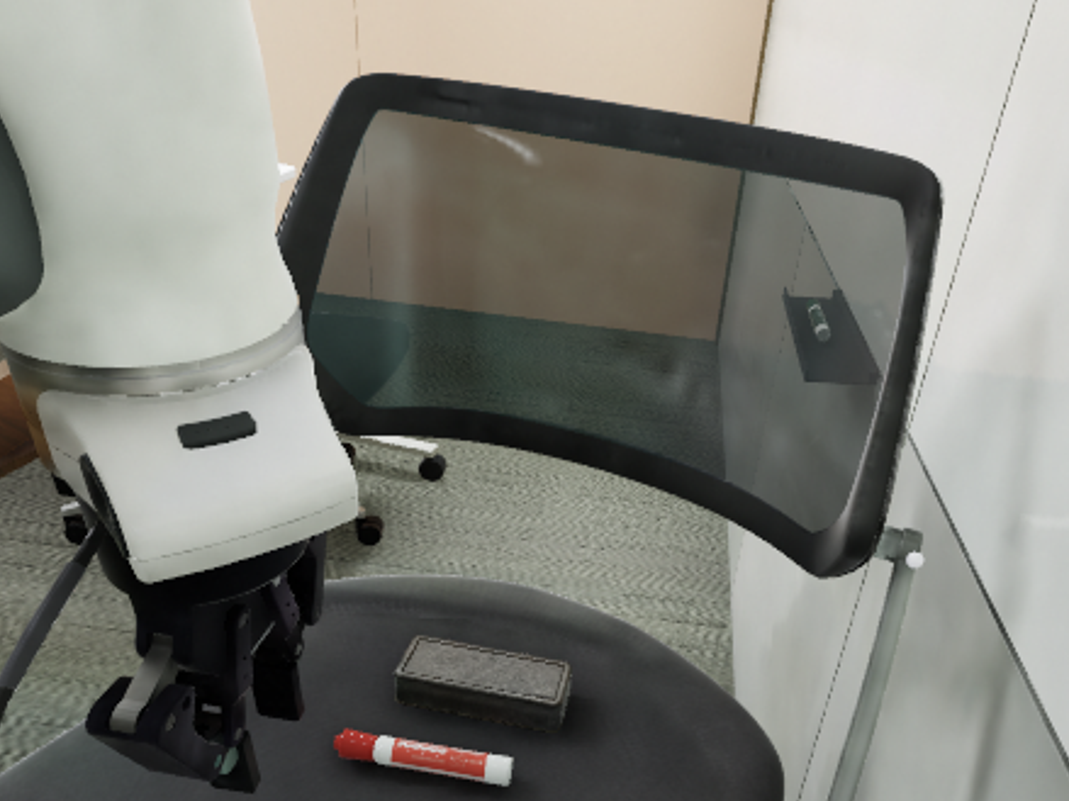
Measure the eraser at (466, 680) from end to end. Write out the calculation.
Real size ≈ 12.8 cm
Opposite edges: (397, 667), (566, 699)
Size in pixels = √((566 − 397)² + (699 − 667)²) = 172 px
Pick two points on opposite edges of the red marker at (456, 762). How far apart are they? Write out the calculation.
Real size ≈ 9.3 cm
Opposite edges: (375, 748), (510, 772)
Size in pixels = √((510 − 375)² + (772 − 748)²) = 137 px
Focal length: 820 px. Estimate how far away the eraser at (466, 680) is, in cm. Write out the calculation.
Depth = focal length × real size ÷ size in pixels = 820 × 12.8 ÷ 172 = 61.0 cm
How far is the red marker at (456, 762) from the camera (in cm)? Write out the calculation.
Depth = focal length × real size ÷ size in pixels = 820 × 9.3 ÷ 137 = 55.7 cm
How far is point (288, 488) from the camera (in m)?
0.239
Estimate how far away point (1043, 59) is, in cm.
57.4
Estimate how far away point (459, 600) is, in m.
0.729
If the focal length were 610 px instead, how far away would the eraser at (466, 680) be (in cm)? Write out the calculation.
Depth = focal length × real size ÷ size in pixels = 610 × 12.8 ÷ 172 = 45.4 cm
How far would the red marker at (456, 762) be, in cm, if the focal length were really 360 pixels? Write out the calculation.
Depth = focal length × real size ÷ size in pixels = 360 × 9.3 ÷ 137 = 24.4 cm
